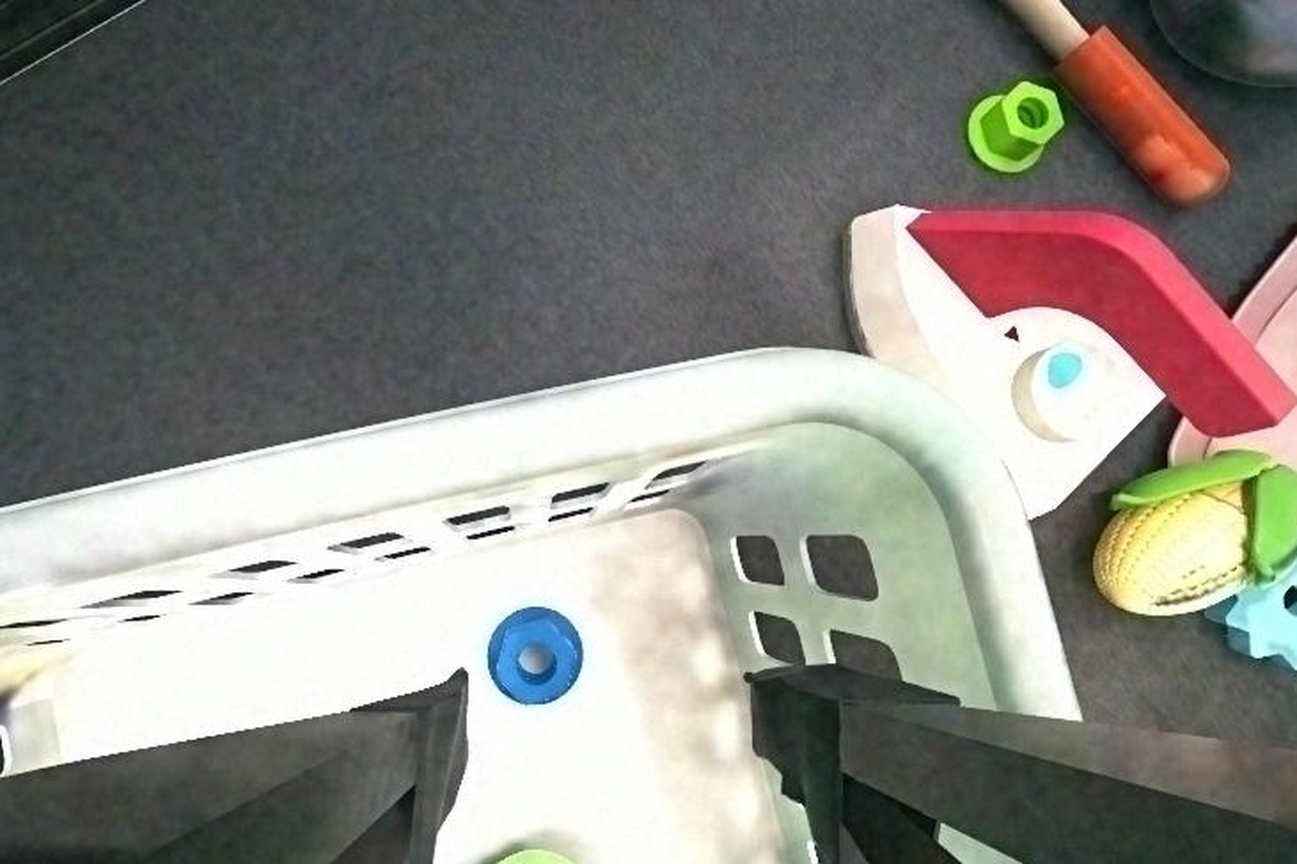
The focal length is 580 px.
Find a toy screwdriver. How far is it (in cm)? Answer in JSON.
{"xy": [1081, 66], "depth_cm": 23.0}
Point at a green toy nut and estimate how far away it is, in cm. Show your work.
Position in the image: (1014, 132)
Edges: (988, 97), (1041, 150)
Span in the image = √((1041 − 988)² + (150 − 97)²) = 75 px
Physical span ≈ 3.1 cm
Depth = focal length × physical span / span in the image = 580 × 3.1 / 75 = 24.0 cm
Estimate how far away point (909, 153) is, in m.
0.236
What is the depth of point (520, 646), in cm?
18.8
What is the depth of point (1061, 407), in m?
0.194
